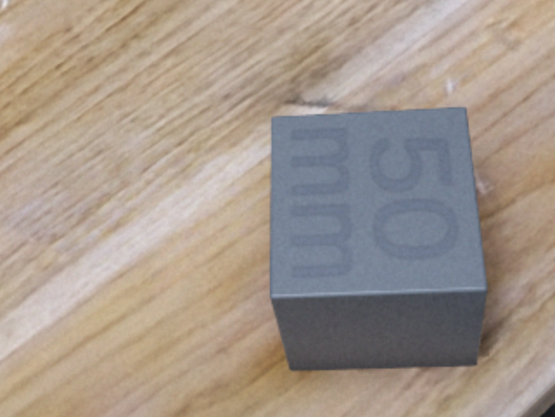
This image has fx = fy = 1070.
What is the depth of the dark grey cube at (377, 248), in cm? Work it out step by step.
Real size ≈ 7.1 cm
Opposite edges: (373, 110), (381, 368)
Size in the image = √((381 − 373)² + (368 − 110)²) = 258 px
Distance = focal length × real size ÷ size in the image = 1070 × 7.1 ÷ 258 = 29.4 cm
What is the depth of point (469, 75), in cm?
35.0
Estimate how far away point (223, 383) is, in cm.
30.0
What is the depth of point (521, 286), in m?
0.31
